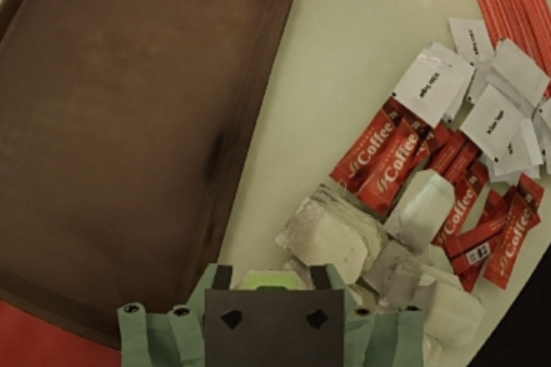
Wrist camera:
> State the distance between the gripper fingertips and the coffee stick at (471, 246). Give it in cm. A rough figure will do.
It measures 18 centimetres.
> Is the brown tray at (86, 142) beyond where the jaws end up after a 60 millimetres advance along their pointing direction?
yes
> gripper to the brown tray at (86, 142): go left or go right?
Easy: left.
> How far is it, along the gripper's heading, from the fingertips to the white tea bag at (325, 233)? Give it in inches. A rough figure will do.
That'd be 3 inches.
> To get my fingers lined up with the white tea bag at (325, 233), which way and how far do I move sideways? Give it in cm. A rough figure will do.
Best guess: 4 centimetres right.
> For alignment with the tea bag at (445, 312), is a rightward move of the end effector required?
yes
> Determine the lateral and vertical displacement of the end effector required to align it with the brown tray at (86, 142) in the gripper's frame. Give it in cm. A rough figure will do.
The gripper should go 16 centimetres left and 6 centimetres up.
